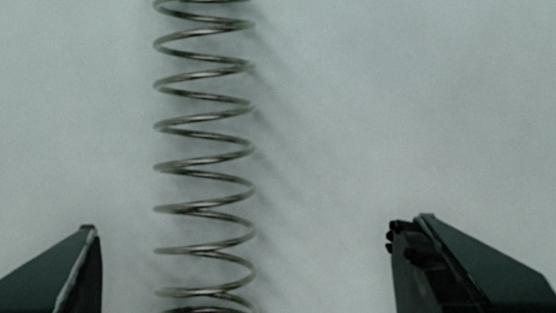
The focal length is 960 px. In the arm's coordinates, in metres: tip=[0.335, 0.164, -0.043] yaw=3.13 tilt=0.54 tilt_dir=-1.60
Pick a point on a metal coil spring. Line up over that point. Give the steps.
Metal coil spring: pixel (248, 64)
Where the gripper would land: (238, 205)
Gap right in the picture ≈ 0.001 m
Gap up in the picture ≈ 0.022 m
Picture right, in the arm's axes = (cos(yaw), sin(yaw)) = (cos(3.13), sin(3.13)) = (-1.000, 0.012)
Picture up, in the arm's axes = (-sin(yaw), cos(yaw)) = (-0.012, -1.000)
Move = gap right * picture right + gap up * picture up = 0.001 * (-1.000, 0.012) + 0.022 * (-0.012, -1.000) = (-0.001, -0.022) m
New position = tip + move = (0.335, 0.164) + (-0.001, -0.022) = (0.334, 0.142) m
Length of the move = sqrt((-0.001)^2 + (-0.022)^2) = 0.022 m
Lined up to begin with (within 0.02 m)? 0.022 >= 0.02, so no
